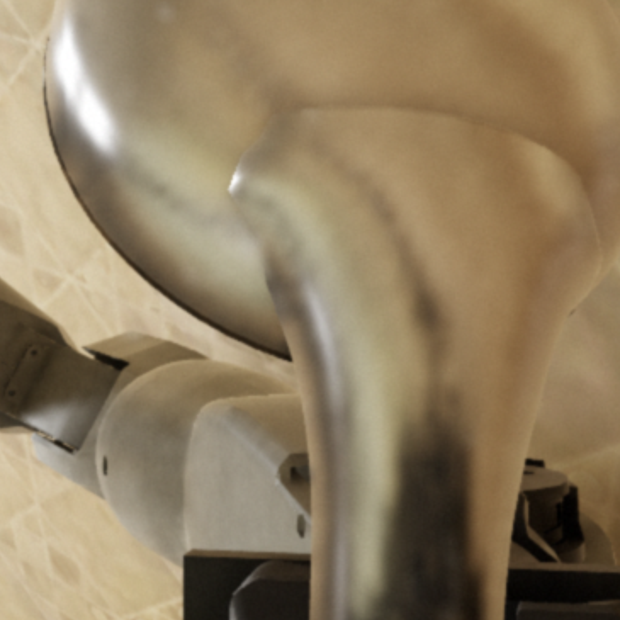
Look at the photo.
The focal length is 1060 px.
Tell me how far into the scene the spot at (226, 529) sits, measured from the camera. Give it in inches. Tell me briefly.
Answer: The distance between the lens and the spot at (226, 529) is 15.6 inches.
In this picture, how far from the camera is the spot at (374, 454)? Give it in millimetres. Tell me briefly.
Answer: The spot at (374, 454) is at a depth of 121 millimetres.
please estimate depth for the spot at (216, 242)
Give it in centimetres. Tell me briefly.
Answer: Along the camera's viewing axis, the spot at (216, 242) is 13.2 centimetres out.
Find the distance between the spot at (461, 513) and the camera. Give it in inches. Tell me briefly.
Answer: The camera sees the spot at (461, 513) at a depth of 4.7 inches.
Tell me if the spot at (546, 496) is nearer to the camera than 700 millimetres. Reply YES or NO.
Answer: YES.
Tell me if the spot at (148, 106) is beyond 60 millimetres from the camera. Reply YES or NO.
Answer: YES.
